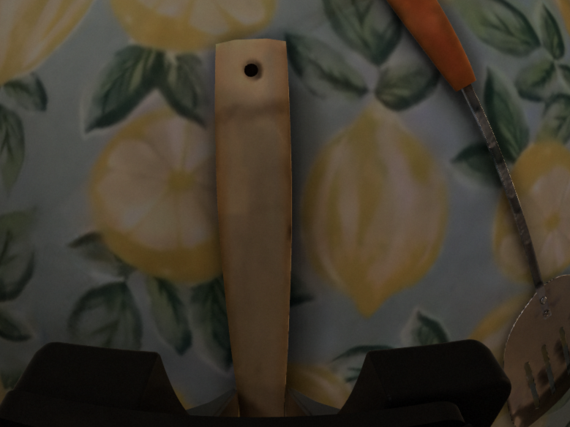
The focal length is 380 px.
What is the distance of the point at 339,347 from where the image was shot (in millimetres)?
164

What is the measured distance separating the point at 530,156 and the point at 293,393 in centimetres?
15.7

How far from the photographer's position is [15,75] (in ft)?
0.447

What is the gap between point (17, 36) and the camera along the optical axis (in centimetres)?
13.4

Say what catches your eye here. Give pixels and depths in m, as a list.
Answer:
- slotted turner (440,46): 0.141 m

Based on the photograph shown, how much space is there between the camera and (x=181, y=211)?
15.1 centimetres

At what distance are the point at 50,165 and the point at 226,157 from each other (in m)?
0.083

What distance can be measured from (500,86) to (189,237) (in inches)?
6.36

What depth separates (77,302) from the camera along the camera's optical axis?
0.150 metres

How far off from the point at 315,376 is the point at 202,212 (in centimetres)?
9.1

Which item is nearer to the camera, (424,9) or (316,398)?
(424,9)

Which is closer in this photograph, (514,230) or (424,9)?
(424,9)

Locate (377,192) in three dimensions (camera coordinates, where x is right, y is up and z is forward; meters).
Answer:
(0.039, 0.009, 0.157)

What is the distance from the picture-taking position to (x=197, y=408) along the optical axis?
0.325ft

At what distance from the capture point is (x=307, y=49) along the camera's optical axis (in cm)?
14.7

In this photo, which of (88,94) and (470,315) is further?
(470,315)

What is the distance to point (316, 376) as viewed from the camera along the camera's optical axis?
6.47 inches

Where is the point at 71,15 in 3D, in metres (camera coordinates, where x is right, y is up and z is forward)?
(-0.096, 0.090, 0.136)
